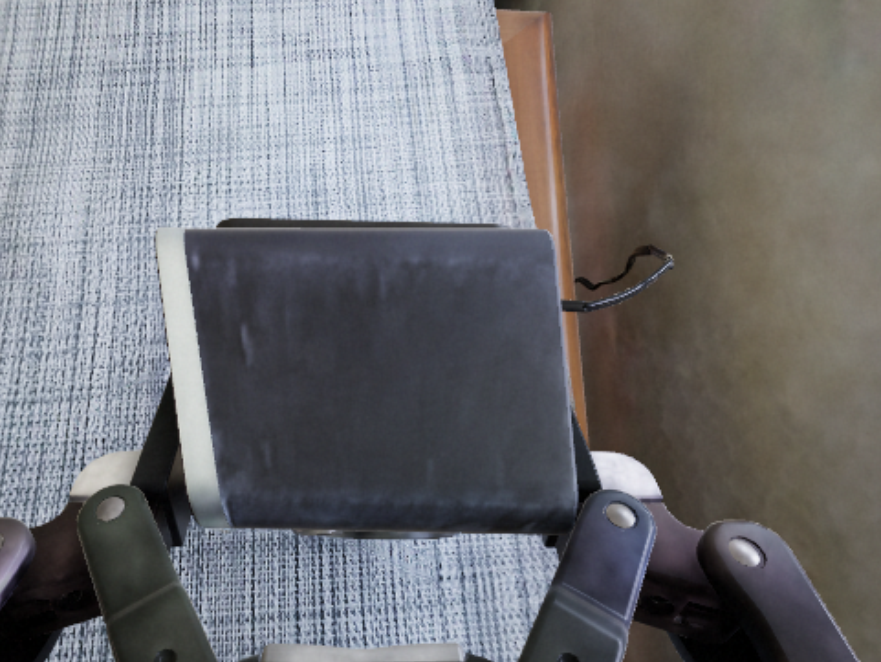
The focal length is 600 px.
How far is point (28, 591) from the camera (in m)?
0.10
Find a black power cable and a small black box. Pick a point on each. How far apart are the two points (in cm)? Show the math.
Black power cable: at (649, 250), depth ~ 22.0 cm
Small black box: at (458, 406), depth ~ 11.0 cm
Offset in the image plane ~ 9.5 cm
Depth offset = 22.0 - 11.0 = 11.0 cm
Straight-line distance = sqrt(offset in the image plane**2 + depth offset**2) = sqrt(9.5**2 + 11.0**2) = 14.5 cm
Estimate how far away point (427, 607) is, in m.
0.21
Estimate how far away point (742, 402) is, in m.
0.26
